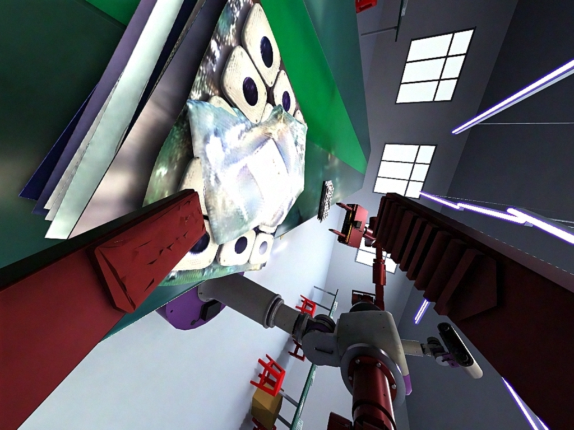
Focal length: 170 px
Let me know whether pixel <325, 36> is farther from the camera than 1400 millimetres. Reply YES or NO.
NO
Tell me the distance between the camera and the plastic bag seen at <242, 164>. Give it in millimetres. Reply in plain English.
The distance between the lens and the plastic bag seen at <242, 164> is 136 millimetres.
how far the plastic bag seen at <242, 164> from the rectangular sheet seen at <253, 52>
Give it in millimetres. Reply in plain English.
The distance of the plastic bag seen at <242, 164> from the rectangular sheet seen at <253, 52> is about 84 millimetres.
Compute the depth of the rectangular sheet seen at <253, 52> in camera coordinates. Give it in millimetres. Reply in plain English.
The z-distance from the camera to the rectangular sheet seen at <253, 52> is 126 millimetres.
